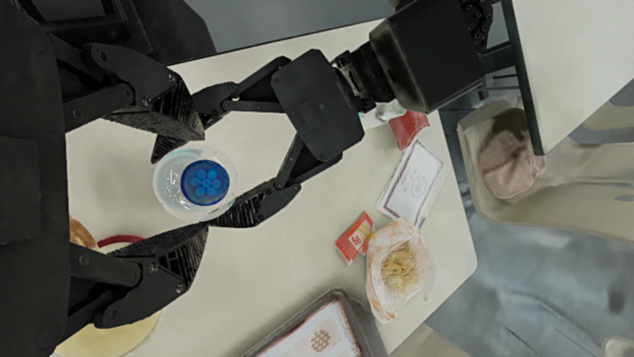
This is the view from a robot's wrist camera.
Question: 20 in: is the pink bag at (502, 148) farther than that from the camera?
Answer: Yes.

Question: How far is the brown serving tray at (371, 331) from me, looking through this camera (inches)? Tell me briefly.
Answer: 20 in.

Question: Tell me the distance from the camera to the point at (352, 78). [inches] Tell me briefly.
Answer: The camera is 10 in from the point at (352, 78).

Question: How distant is the red packet at (359, 233) from the pink bag at (502, 148) (inches)? Tell me briefly.
Answer: The distance is about 36 in.

